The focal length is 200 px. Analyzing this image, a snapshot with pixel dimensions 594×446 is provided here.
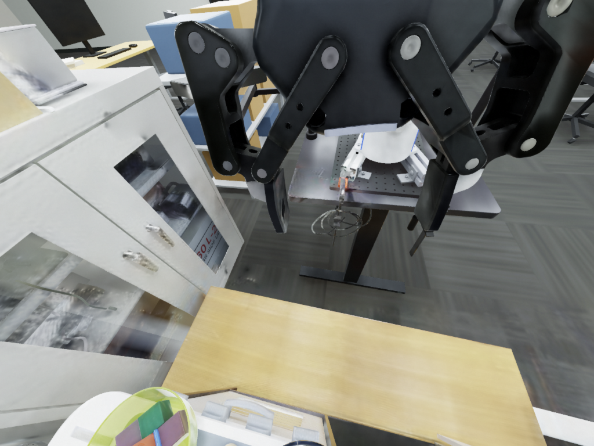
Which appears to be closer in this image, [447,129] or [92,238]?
[447,129]

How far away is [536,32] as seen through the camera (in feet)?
0.203

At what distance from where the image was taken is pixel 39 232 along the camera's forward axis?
0.437 meters

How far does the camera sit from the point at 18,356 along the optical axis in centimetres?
42.6

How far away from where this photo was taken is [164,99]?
2.304ft

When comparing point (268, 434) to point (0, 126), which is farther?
point (0, 126)

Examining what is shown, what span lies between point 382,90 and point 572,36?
0.055 metres

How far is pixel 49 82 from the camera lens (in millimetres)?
497

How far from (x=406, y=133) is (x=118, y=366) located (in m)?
1.139

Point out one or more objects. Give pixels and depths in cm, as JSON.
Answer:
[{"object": "green block", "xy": [165, 411], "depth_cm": 25.0}, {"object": "cabinet door", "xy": [114, 176], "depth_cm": 57.2}]

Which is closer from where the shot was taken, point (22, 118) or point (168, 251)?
point (22, 118)

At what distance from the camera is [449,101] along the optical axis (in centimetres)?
7.2

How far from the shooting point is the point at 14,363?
0.421 m

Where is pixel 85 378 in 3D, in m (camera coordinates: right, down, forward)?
(-0.599, 0.439, 0.553)

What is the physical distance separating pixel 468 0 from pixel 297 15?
54 mm

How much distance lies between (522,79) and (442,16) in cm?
4.4

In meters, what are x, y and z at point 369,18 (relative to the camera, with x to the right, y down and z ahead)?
(0.025, -0.069, 0.066)

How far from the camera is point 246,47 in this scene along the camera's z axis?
0.079 m
